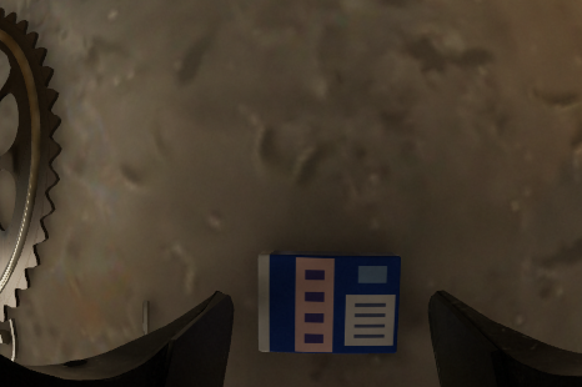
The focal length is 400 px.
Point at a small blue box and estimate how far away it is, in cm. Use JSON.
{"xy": [357, 285], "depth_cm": 15.3}
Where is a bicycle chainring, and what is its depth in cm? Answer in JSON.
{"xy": [1, 280], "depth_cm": 16.8}
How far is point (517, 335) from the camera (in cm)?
8.9
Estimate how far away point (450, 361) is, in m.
0.116
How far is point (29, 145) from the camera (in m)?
0.172
